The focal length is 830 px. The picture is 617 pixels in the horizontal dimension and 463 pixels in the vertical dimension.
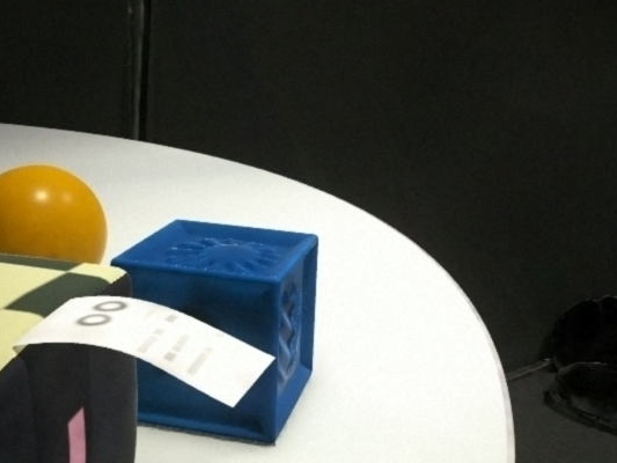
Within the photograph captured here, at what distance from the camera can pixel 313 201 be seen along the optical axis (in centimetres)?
57.7

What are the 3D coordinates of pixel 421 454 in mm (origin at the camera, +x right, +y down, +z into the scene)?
(35, 69, 257)

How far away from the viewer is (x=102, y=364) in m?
0.158

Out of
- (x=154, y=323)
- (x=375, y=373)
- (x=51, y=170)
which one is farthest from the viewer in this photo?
(x=51, y=170)

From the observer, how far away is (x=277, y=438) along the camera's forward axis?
258mm

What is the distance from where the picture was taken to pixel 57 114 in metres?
1.163

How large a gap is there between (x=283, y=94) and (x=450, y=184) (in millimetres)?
493

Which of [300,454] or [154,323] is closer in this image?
[154,323]

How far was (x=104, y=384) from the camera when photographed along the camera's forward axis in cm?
15.9

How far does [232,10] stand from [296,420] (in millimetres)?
1073

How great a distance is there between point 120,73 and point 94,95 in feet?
0.169

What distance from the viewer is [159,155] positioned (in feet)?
2.339

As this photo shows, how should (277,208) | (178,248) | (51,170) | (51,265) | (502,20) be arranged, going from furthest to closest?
(502,20) → (277,208) → (51,170) → (178,248) → (51,265)

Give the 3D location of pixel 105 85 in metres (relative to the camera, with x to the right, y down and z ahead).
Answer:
(-0.292, -0.211, 1.195)

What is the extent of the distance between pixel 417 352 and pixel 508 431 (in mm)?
65

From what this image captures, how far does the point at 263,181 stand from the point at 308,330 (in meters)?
0.347

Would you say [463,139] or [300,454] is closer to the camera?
[300,454]

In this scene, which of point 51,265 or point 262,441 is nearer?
point 51,265

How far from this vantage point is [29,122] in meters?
1.142

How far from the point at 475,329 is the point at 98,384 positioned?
233mm

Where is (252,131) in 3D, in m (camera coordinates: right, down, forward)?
(-0.090, -0.162, 1.344)

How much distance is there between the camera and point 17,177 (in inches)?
13.71

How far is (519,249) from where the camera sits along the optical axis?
6.302 ft
